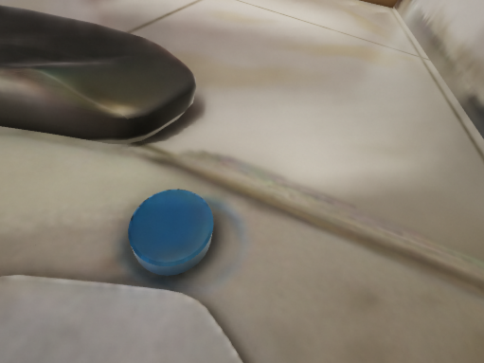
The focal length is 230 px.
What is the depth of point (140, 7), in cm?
24.7
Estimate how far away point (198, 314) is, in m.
0.07
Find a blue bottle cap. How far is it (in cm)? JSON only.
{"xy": [158, 241], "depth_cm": 7.8}
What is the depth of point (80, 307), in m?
0.07
